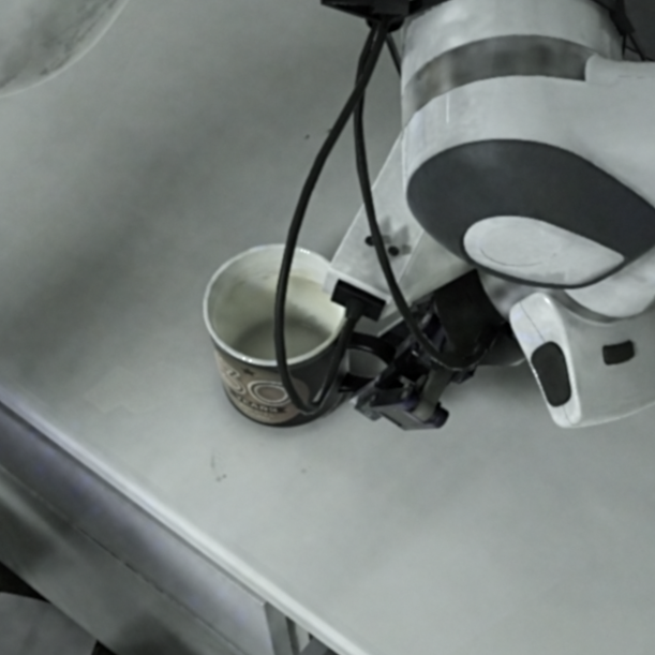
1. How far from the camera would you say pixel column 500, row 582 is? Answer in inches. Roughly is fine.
Roughly 30 inches.
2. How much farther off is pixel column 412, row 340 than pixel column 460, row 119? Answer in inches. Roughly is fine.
9 inches, approximately.
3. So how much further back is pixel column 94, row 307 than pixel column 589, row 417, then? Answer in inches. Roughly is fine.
About 11 inches further away.
